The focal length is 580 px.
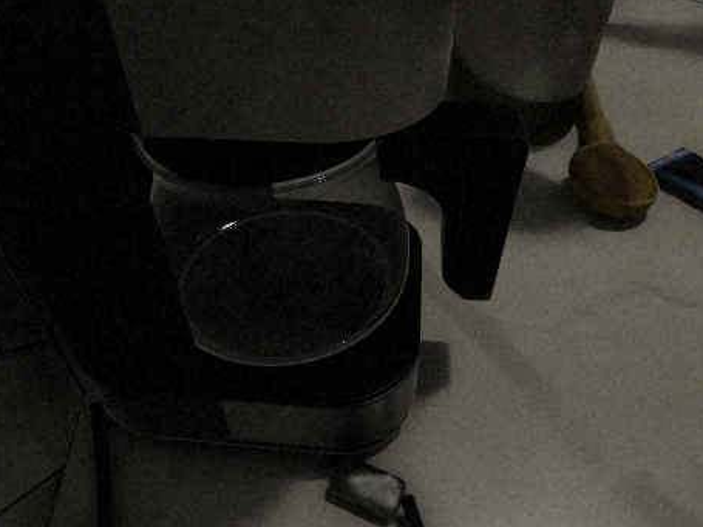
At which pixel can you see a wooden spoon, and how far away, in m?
(607, 186), 0.422 m

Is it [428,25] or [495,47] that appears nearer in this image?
[428,25]

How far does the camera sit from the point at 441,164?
22.7 cm

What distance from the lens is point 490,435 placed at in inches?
11.19

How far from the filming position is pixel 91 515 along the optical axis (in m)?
0.259

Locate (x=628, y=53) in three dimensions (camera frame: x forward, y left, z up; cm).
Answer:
(60.2, -28.7, 21.8)

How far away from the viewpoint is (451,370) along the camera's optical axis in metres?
0.313

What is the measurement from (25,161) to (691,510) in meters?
0.294

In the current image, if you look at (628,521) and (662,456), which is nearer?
(628,521)

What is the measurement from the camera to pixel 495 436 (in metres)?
0.284

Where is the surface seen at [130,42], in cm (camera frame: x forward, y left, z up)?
(14.4, 5.5, 5.5)

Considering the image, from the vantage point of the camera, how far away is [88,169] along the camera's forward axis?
0.174 meters

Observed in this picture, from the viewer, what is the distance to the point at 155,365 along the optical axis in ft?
0.787

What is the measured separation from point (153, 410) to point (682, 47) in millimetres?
631

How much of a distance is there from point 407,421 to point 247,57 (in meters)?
0.203

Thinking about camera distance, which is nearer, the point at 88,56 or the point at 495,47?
the point at 88,56

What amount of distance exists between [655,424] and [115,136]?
0.274m

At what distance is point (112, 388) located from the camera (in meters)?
0.259
